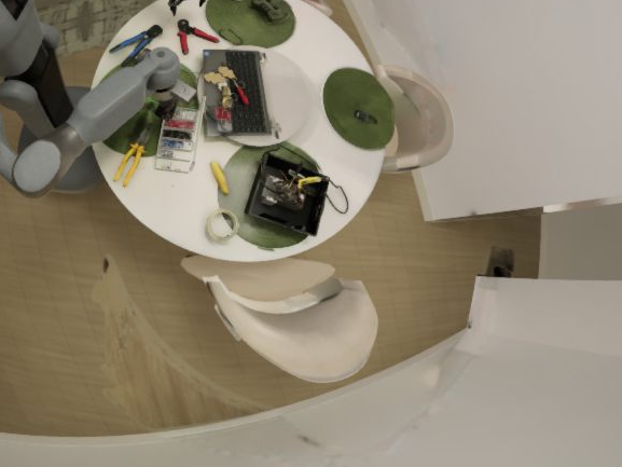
So how far away from us is the green placemat near (251, 28) in this picture in millimetres? Leave out the unit.
982
Any idea how far the spot at (140, 55) is from the green placemat near (251, 28) in millimetres? Leave out the unit.
646
In this picture, how far from the camera is the black plastic box near (307, 218) in millimetres? Leave out the unit.
1038
How far back from the lens is the spot at (64, 184) in millimetres? Leave out the unit.
1080
Estimate how far from the lens the blue wire stripper near (155, 30) is. Report lengths in millimetres. Leave out the unit.
803
Which one is closer up, the spot at (386, 107) or the spot at (258, 94)?
spot at (258, 94)
From where this photo was taken, how far away is the clear compartment box near (182, 164) in millimetres? Leave out the unit.
873
Would you say the spot at (245, 221) or the spot at (140, 55) is farther from the camera?
spot at (245, 221)
